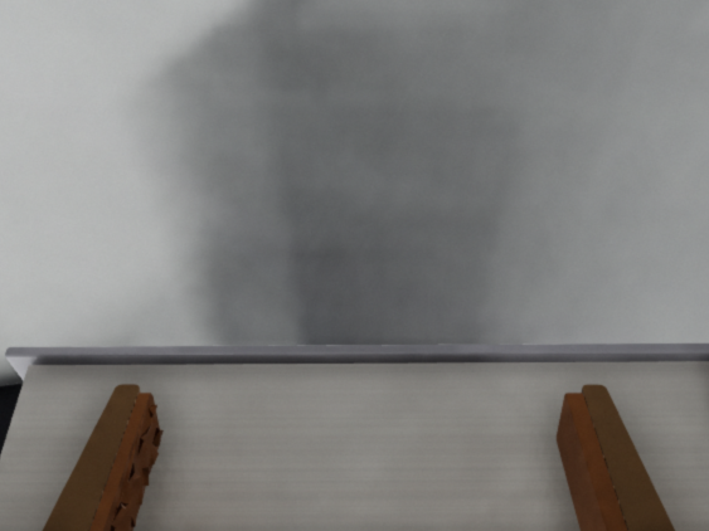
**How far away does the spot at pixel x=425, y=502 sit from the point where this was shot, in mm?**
Depth: 142 mm.

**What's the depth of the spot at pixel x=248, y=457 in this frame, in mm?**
Roughly 148 mm.

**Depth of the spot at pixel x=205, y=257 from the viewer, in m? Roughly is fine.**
It's about 0.24 m away.

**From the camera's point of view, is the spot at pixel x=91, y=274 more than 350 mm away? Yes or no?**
No

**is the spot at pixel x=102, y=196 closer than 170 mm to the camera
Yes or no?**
No

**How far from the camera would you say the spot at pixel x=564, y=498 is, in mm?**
About 141 mm from the camera.

